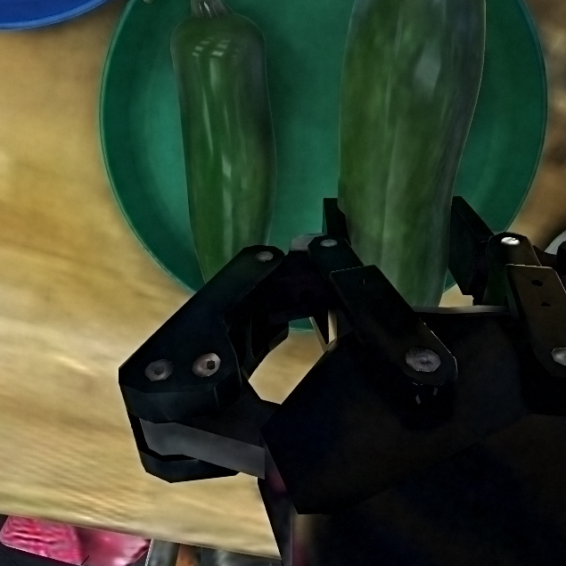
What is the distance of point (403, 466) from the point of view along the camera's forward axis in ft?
0.212

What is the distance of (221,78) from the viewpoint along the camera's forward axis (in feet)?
0.486

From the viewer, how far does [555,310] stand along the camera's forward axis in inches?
3.39

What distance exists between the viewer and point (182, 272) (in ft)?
0.725

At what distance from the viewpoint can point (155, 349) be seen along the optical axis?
8.7 centimetres

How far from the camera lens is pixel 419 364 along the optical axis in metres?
0.073

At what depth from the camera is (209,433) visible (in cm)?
7.9

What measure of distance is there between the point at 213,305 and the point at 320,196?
127 millimetres

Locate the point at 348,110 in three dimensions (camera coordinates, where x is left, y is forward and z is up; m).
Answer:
(-0.020, 0.129, 0.052)

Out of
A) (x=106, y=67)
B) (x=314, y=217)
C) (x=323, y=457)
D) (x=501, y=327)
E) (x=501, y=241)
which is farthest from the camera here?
(x=314, y=217)

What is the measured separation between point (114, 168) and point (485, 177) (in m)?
0.171

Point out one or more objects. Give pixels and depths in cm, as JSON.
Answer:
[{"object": "thick green pepper", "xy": [236, 188], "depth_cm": 17.0}, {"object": "large green vegetable", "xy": [403, 213], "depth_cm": 13.5}]

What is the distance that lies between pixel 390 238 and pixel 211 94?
0.262 ft

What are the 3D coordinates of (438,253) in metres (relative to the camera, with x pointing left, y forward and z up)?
(-0.054, 0.146, 0.010)

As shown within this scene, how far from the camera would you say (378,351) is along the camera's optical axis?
0.257 ft

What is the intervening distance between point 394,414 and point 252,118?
0.407ft

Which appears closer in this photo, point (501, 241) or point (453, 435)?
point (453, 435)

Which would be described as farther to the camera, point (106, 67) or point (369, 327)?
point (106, 67)
